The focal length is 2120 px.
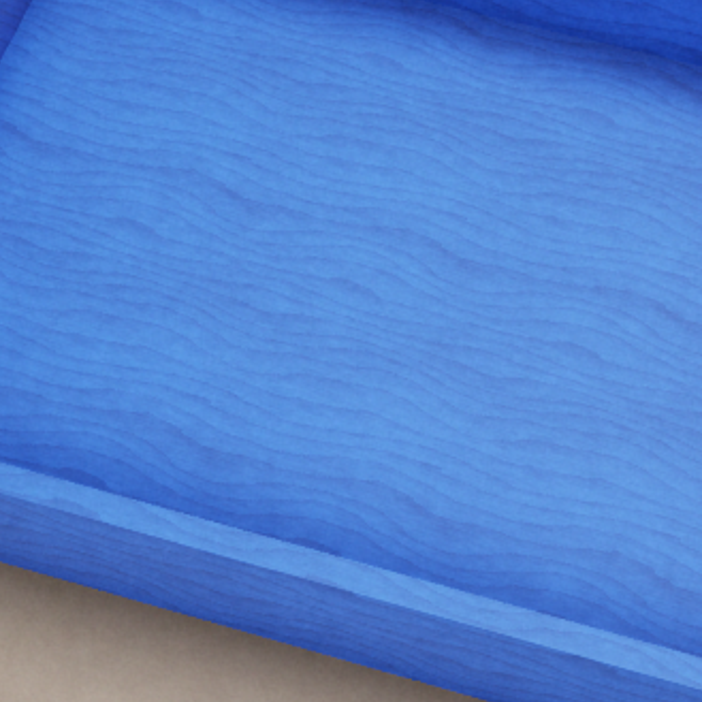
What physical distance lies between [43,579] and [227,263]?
10.6cm

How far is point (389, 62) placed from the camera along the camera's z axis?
0.63 m

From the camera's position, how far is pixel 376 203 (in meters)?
0.60

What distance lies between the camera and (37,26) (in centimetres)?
63.7

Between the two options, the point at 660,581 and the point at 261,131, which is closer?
the point at 660,581

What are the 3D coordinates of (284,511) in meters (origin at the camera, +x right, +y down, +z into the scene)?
(-0.017, 0.041, 0.545)

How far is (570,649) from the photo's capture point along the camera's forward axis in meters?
0.48

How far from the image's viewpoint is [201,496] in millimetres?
548

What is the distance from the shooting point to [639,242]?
0.59m

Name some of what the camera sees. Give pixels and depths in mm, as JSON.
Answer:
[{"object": "box", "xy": [568, 250], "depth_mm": 590}]

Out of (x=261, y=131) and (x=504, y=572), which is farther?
(x=261, y=131)

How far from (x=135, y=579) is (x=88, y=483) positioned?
37 mm

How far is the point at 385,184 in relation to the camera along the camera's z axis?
1.979ft

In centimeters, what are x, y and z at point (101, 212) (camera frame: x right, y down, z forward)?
(-7.0, -3.9, 59.8)

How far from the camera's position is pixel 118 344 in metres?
0.57

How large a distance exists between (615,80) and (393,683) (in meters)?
0.20

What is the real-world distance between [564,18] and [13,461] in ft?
0.69

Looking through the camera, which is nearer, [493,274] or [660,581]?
[660,581]
